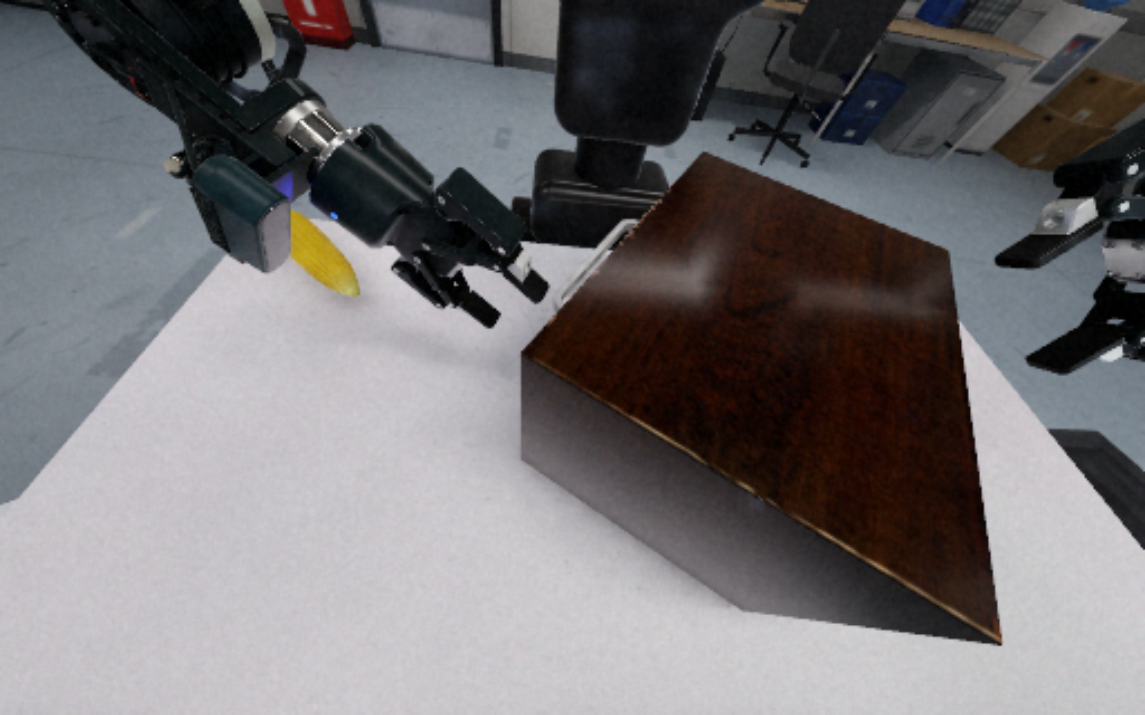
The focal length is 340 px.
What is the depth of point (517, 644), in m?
0.28
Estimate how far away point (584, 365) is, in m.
0.20
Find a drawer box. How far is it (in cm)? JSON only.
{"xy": [808, 363], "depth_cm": 22.0}
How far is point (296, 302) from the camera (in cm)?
44.2
